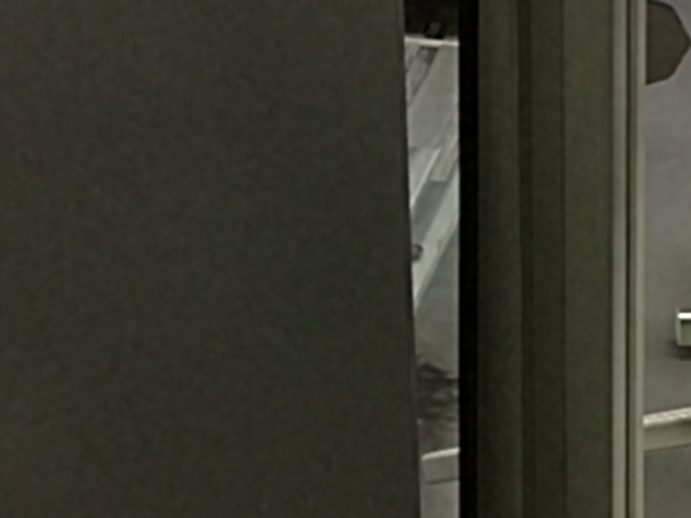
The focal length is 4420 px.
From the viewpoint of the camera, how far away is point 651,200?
1.758 m

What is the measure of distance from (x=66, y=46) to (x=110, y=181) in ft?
0.099

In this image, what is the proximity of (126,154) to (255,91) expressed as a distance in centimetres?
3.3

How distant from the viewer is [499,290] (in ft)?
2.806

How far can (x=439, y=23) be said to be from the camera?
1.903m

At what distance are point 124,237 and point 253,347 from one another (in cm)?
3.4

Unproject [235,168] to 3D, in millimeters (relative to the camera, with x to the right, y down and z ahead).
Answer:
(-21, -17, 854)

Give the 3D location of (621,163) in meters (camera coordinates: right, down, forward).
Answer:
(0.052, -0.018, 0.840)

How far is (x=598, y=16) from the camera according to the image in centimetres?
81.8

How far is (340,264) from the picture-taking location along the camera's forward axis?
858 mm

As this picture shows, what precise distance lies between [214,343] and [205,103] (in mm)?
55

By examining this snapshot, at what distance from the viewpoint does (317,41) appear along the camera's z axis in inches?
32.79

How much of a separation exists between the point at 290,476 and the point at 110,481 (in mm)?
40

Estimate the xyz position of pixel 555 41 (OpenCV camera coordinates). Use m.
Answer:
(0.040, -0.041, 0.834)

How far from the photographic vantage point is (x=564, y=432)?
0.869 meters

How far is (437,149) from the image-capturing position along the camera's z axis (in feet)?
5.890

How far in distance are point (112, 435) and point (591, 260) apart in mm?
113

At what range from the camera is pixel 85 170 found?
0.865 metres
